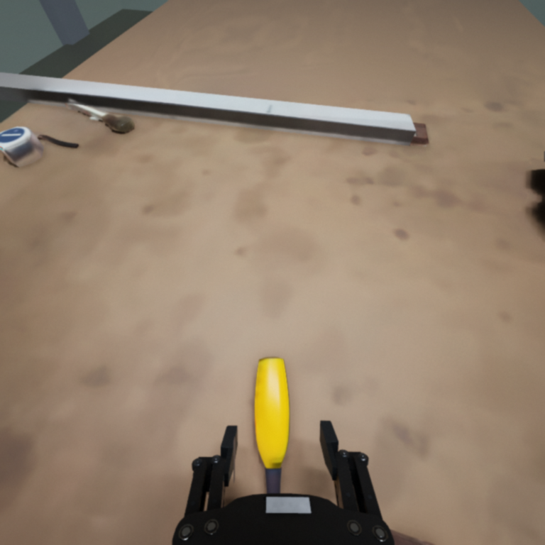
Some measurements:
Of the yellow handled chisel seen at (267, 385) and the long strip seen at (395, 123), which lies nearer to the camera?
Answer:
the yellow handled chisel
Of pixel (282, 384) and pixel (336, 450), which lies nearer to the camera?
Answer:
pixel (336, 450)
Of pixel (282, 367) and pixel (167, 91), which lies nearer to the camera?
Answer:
pixel (282, 367)
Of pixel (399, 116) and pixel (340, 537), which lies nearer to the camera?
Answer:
pixel (340, 537)
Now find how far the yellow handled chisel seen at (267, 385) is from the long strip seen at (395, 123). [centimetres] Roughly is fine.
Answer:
47 centimeters
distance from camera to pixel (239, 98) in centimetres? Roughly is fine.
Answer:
49 centimeters
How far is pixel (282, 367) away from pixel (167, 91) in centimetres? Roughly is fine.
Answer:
55 centimeters
